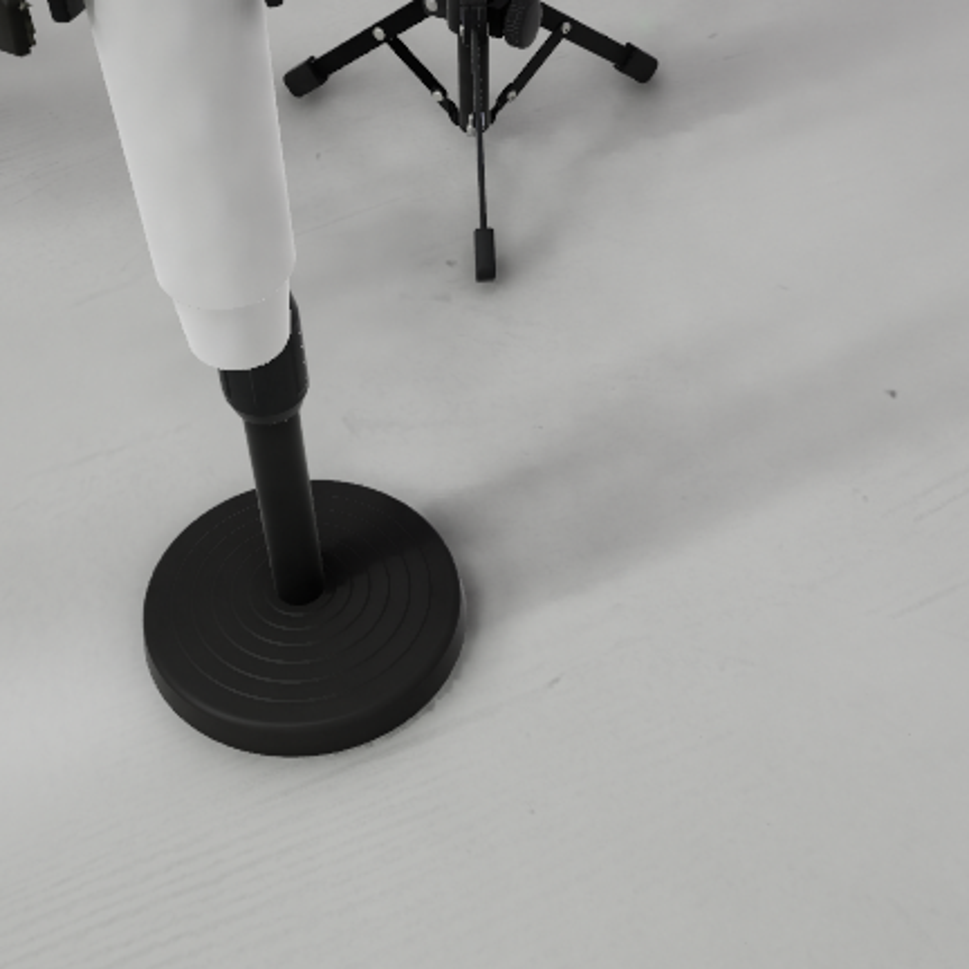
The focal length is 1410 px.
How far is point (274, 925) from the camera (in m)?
0.419
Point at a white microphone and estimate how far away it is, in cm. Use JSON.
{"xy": [223, 265], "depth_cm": 29.7}
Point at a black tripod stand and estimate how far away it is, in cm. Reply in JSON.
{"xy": [474, 37], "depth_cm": 59.6}
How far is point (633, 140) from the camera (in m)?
0.666
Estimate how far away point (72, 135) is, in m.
0.684
